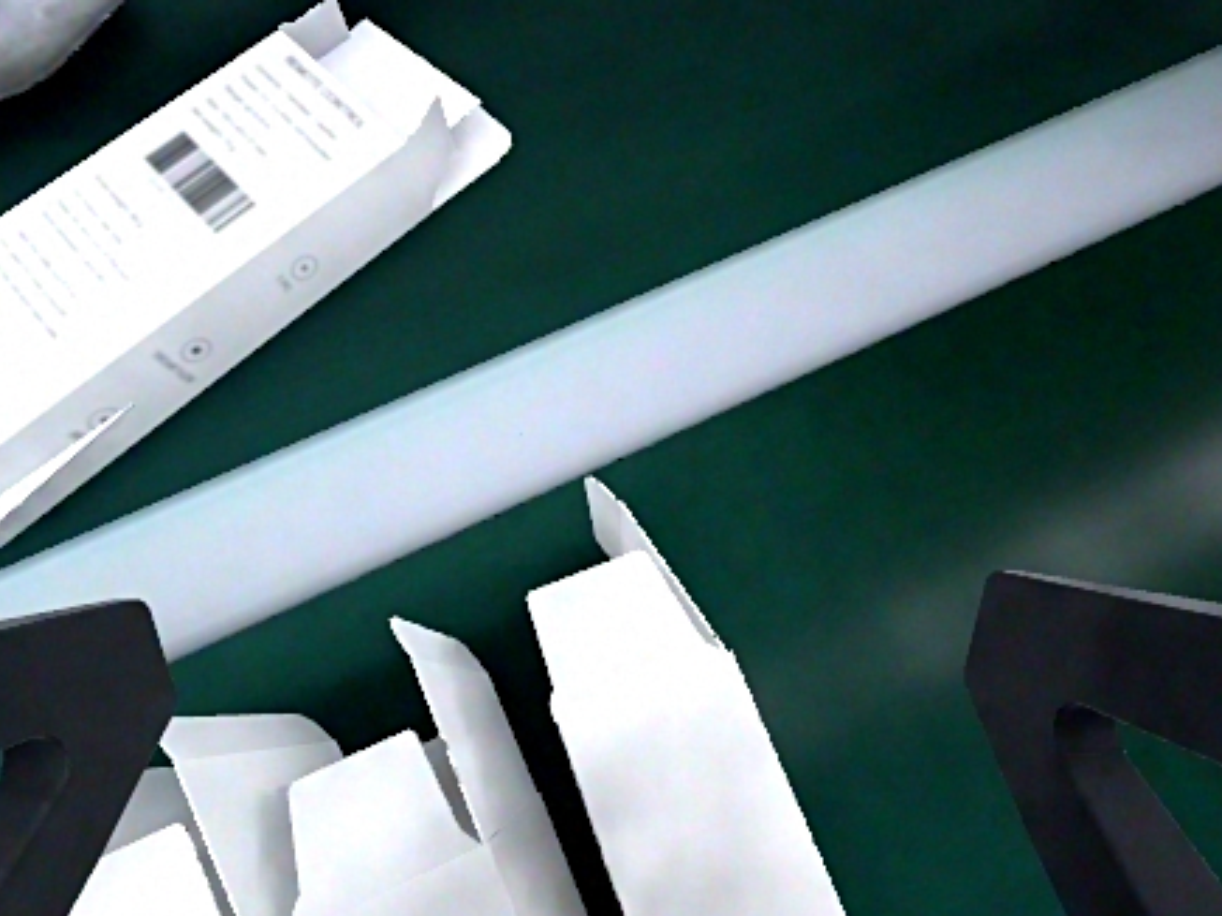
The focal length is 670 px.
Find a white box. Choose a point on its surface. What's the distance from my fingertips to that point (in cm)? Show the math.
Where the fingertips would meet: pixel (567, 639), depth ~ 7.4 cm
White box: pixel (661, 698), depth ~ 10.5 cm
Ahead = object depth - fingertip depth = 10.5 - 7.4 = 3.1 cm
Right of the fingertips ~ 1.3 cm
Down from the fingertips ~ 1.6 cm
Total distance = sqrt(ahead**2 + right**2 + down**2) = sqrt(3.1**2 + 1.3**2 + 1.6**2) = 3.7 cm
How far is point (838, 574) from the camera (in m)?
0.171
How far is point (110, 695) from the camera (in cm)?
6.6
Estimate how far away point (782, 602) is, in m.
0.170
